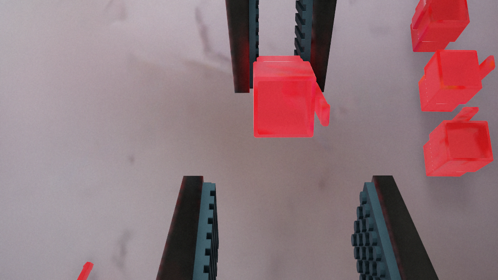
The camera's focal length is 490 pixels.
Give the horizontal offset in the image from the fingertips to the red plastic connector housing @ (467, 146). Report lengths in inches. right 3.3in
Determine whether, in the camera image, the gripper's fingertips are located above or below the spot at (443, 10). below
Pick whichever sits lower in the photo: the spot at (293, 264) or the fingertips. the spot at (293, 264)
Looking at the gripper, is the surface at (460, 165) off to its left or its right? right
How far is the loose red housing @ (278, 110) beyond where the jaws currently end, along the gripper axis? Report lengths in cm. approx. 3.9cm
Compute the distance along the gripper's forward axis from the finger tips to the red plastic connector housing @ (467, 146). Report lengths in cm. approx. 7.5cm
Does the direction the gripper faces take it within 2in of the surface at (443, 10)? no
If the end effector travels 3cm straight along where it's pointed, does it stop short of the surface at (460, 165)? yes
